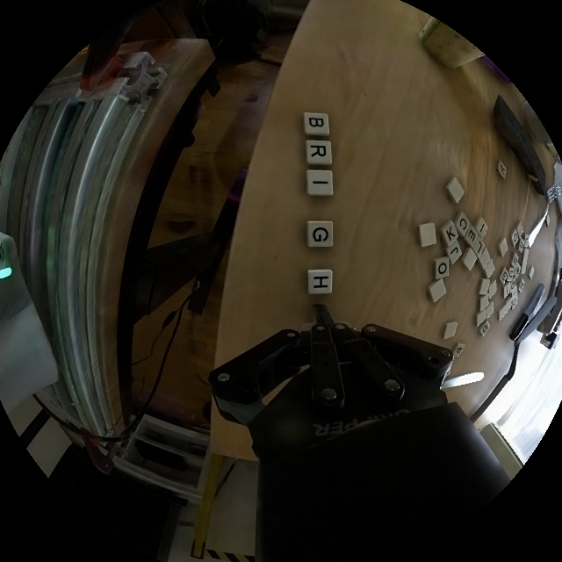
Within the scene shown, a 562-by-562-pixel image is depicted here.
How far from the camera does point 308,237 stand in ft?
0.491

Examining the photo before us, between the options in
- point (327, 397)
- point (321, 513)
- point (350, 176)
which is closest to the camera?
point (321, 513)

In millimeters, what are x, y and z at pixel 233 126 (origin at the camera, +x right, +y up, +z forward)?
(-216, 697, 756)

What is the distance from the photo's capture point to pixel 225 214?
71.7cm

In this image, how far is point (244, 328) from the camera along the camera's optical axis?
176 millimetres

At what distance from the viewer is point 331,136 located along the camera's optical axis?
0.131 metres

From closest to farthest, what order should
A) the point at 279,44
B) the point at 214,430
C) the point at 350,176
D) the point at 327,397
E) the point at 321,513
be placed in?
the point at 321,513 < the point at 327,397 < the point at 350,176 < the point at 214,430 < the point at 279,44

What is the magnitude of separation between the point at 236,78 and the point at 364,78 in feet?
3.376

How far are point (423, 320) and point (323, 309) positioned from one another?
11.9 cm

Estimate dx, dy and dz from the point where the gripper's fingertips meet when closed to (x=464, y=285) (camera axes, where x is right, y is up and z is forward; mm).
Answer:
(172, 22, 0)

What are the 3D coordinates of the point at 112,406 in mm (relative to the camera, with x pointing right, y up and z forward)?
(-254, -189, 205)

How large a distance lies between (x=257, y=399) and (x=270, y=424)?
0.019 metres

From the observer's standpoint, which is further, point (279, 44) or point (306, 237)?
point (279, 44)

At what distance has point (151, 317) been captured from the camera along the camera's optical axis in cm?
101.7

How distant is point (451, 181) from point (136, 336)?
1468 millimetres

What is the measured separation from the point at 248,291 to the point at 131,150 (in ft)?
0.495

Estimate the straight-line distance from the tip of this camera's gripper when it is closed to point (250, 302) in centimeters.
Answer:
5.6

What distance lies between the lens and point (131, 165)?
0.116 metres

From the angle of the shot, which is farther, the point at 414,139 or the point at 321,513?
the point at 414,139

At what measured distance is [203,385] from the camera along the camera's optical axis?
1147mm

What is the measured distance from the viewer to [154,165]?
148 millimetres

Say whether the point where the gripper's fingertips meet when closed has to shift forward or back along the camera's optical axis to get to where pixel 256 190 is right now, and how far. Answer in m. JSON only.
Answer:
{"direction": "back", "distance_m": 0.024}

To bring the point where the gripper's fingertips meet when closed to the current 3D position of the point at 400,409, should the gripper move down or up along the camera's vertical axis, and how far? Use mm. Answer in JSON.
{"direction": "down", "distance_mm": 20}

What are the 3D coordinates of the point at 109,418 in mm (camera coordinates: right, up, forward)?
(-281, -225, 208)

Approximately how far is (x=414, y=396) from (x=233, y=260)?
0.146 meters

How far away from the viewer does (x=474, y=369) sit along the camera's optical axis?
210 millimetres
